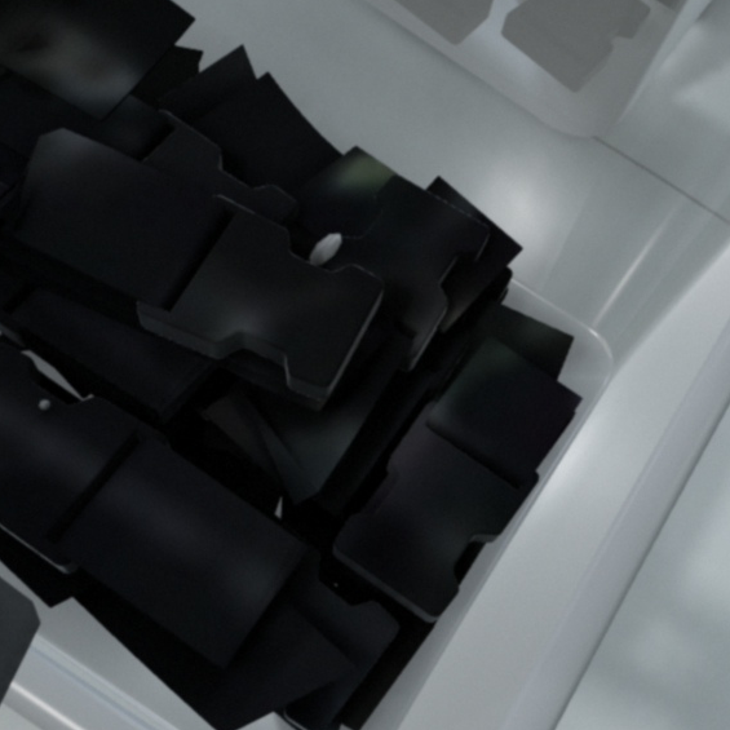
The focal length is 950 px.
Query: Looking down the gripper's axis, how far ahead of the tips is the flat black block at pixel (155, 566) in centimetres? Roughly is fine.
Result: 12
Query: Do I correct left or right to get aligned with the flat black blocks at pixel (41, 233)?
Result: left
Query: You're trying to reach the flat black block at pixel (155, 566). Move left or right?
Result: left
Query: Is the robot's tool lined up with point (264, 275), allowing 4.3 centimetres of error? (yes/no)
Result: No
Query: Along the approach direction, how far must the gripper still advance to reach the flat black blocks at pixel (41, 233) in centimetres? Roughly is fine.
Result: 18
